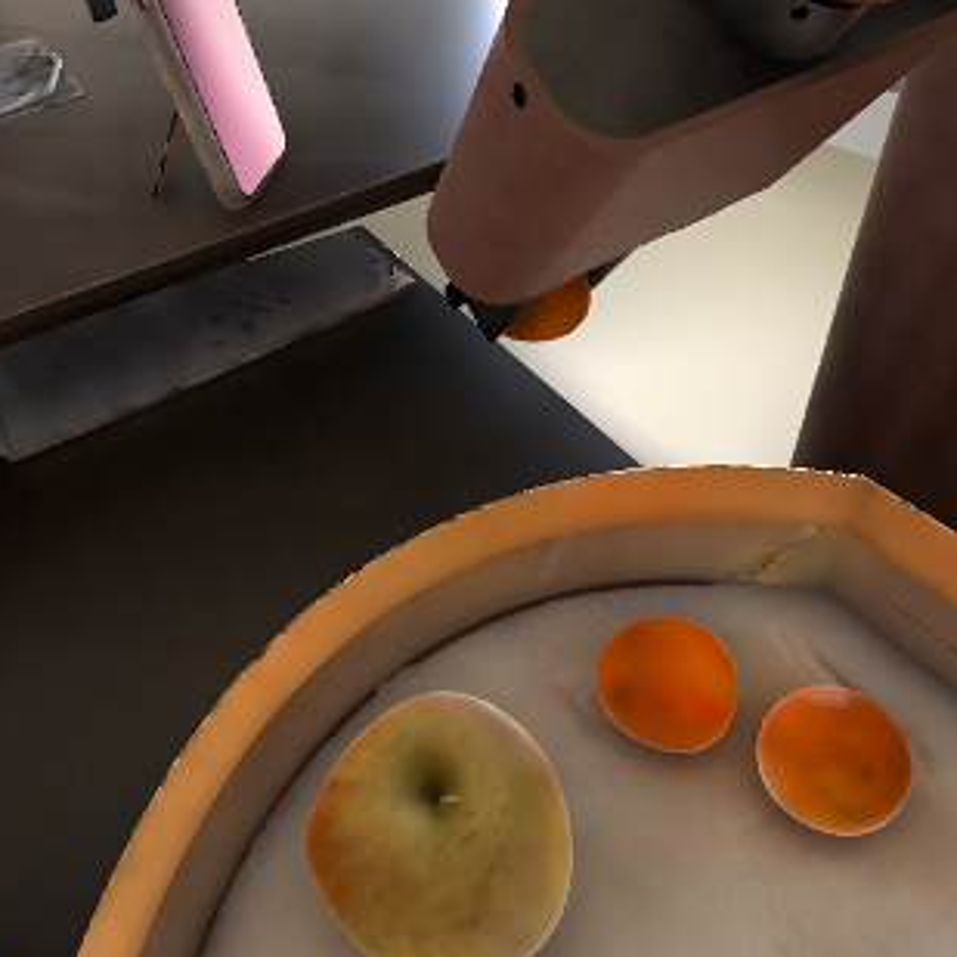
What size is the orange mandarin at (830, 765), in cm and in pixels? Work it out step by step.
True span ~ 4.3 cm
Edge pixels: (785, 811), (885, 711)
Apparent span = sqrt((885 - 785)**2 + (811 - 711)**2) = 141 px
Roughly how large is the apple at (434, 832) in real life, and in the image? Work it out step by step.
True span ~ 7.2 cm
Edge pixels: (348, 746), (544, 942)
Apparent span = sqrt((544 - 348)**2 + (942 - 746)**2) = 277 px
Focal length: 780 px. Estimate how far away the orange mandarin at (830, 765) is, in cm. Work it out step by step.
Depth = focal length * true span / apparent span = 780 * 4.3 / 141 = 23.8 cm
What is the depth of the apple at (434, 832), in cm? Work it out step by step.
Depth = focal length * true span / apparent span = 780 * 7.2 / 277 = 20.3 cm
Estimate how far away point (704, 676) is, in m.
0.26
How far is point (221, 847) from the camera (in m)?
0.25
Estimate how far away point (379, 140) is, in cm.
42.4
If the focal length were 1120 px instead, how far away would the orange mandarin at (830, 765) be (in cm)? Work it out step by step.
Depth = focal length * true span / apparent span = 1120 * 4.3 / 141 = 34.2 cm
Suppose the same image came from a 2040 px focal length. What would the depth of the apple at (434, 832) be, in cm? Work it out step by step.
Depth = focal length * true span / apparent span = 2040 * 7.2 / 277 = 53.0 cm
